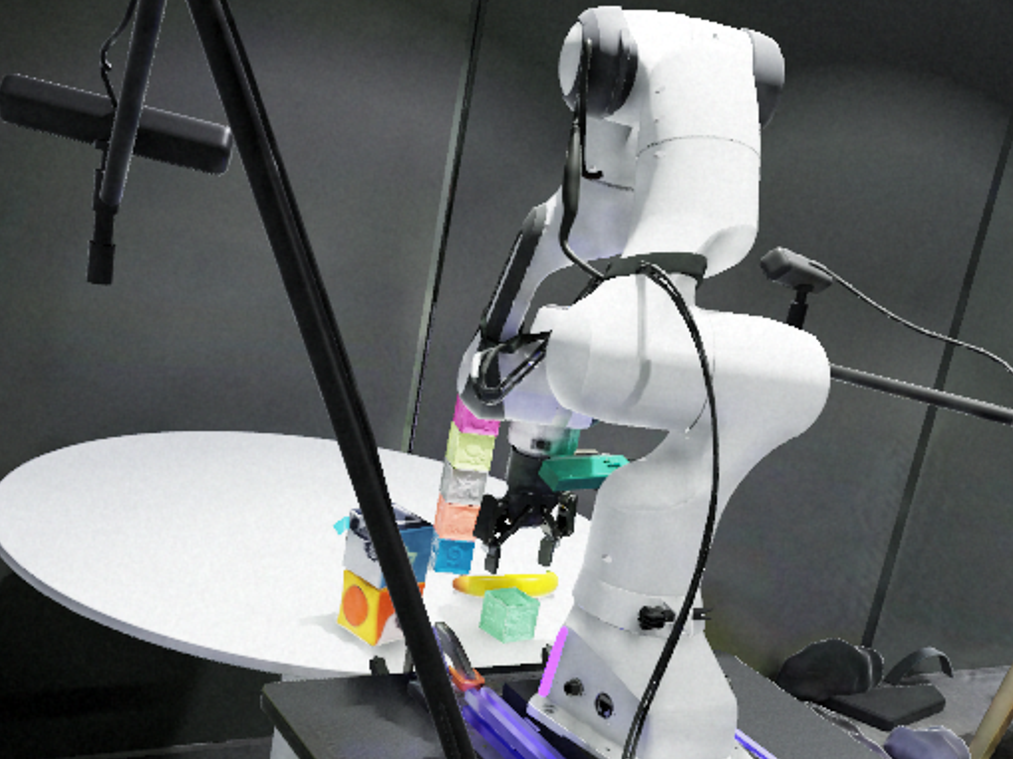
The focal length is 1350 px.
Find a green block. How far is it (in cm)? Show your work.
Pixel: (513, 605)
Endpoints: (481, 610), (535, 619)
Size in the image = √((535 − 481)² + (619 − 610)²) = 55 px
Actual size ≈ 7.2 cm
Depth = focal length × actual size / size in the image = 1350 × 7.2 / 55 = 176.7 cm
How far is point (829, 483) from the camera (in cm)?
335.7
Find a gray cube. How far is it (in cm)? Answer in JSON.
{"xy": [449, 485], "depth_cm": 191.4}
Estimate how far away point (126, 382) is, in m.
2.462
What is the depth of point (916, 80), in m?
3.033
